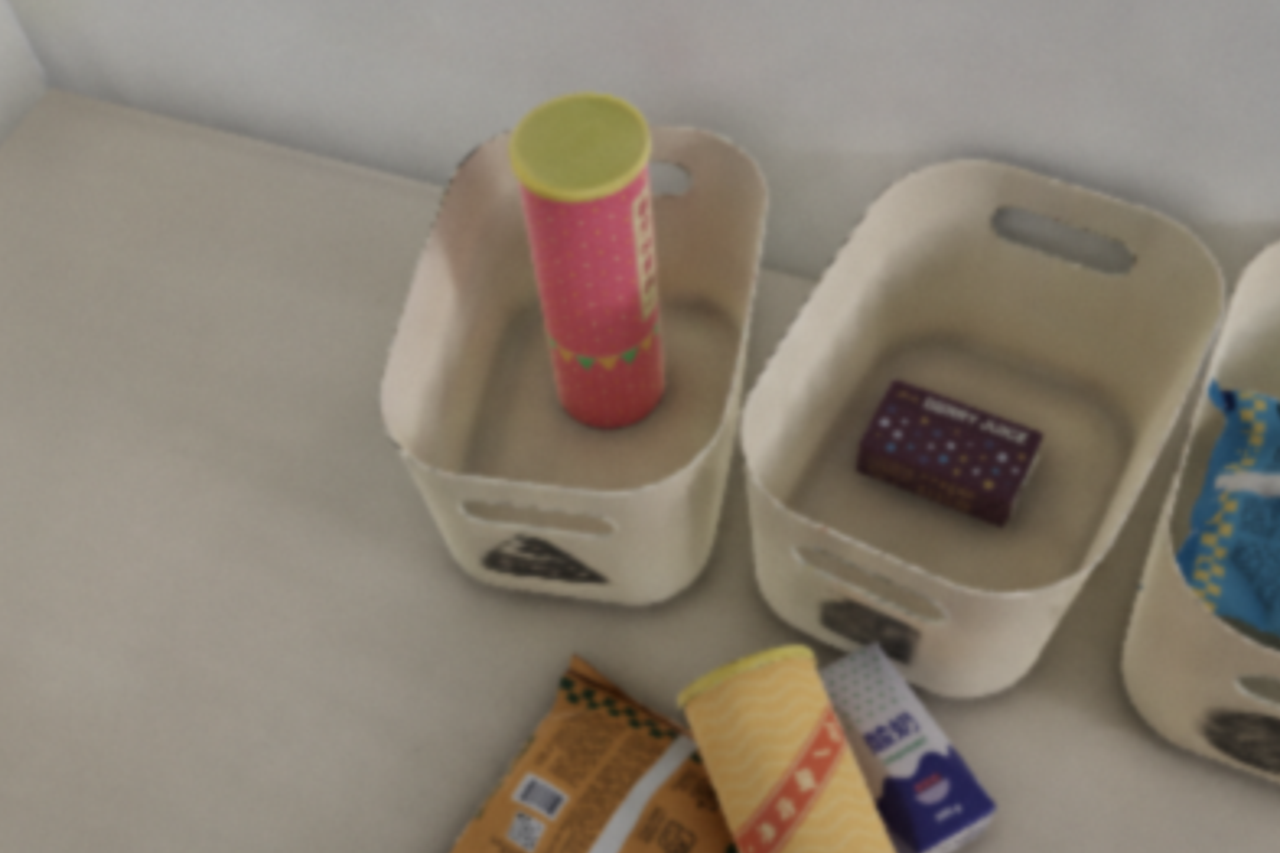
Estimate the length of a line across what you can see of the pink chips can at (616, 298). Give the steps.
Physical size ≈ 6.3 cm
Edges: (544, 310), (657, 292)
Size in the image = sqrt((657 - 544)^2 + (310 - 292)^2) = 114 px
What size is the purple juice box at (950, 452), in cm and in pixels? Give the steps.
Physical size ≈ 8.8 cm
Edges: (870, 422), (1025, 481)
Size in the image = sqrt((1025 - 870)^2 + (481 - 422)^2) = 166 px
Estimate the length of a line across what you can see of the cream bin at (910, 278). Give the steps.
Physical size ≈ 26.8 cm
Edges: (841, 647), (1072, 185)
Size in the image = sqrt((1072 - 841)^2 + (647 - 185)^2) = 517 px
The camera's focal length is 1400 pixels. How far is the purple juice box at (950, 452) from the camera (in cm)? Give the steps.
Depth = focal length * physical size / size in the image = 1400 * 8.8 / 166 = 74.2 cm
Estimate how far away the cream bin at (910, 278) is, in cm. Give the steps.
Depth = focal length * physical size / size in the image = 1400 * 26.8 / 517 = 72.6 cm
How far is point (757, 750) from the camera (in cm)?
63.6
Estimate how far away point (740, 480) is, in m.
0.82
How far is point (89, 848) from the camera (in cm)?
75.2
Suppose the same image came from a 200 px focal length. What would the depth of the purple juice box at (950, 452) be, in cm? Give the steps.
Depth = focal length * physical size / size in the image = 200 * 8.8 / 166 = 10.6 cm
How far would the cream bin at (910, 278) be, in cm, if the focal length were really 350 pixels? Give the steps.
Depth = focal length * physical size / size in the image = 350 * 26.8 / 517 = 18.1 cm
